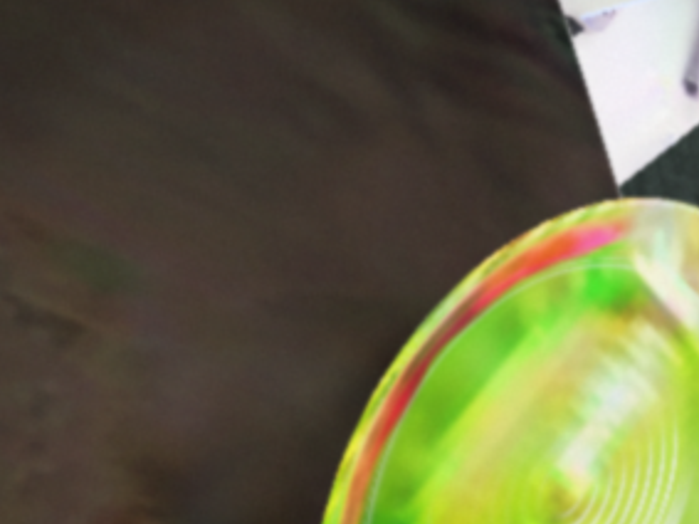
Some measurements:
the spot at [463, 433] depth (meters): 0.181
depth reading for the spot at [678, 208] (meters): 0.176
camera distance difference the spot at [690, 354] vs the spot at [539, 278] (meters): 0.039
